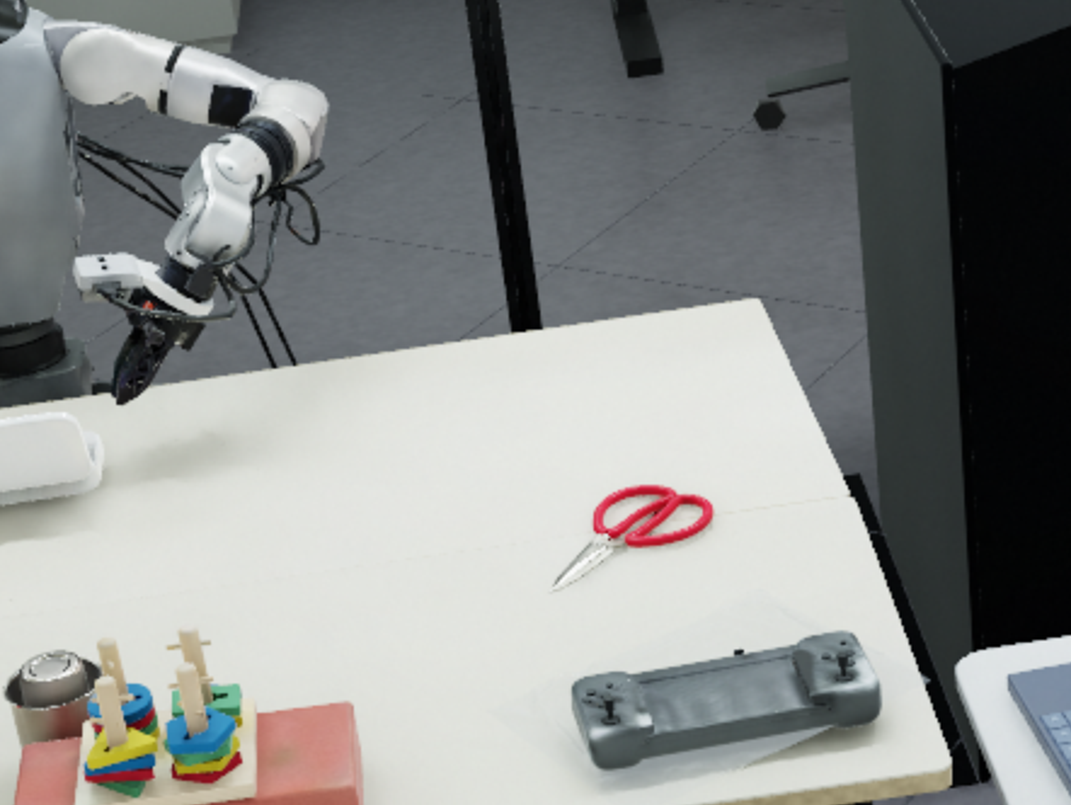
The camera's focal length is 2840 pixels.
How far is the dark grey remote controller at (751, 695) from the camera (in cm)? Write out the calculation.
Real span ≈ 21.2 cm
Endpoints: (577, 727), (874, 673)
Apparent span = √((874 − 577)² + (727 − 673)²) = 302 px
Depth = focal length × real span ÷ apparent span = 2840 × 21.2 ÷ 302 = 199.4 cm
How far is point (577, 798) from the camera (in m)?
1.981
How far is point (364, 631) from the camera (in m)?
2.221
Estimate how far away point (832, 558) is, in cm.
221.9
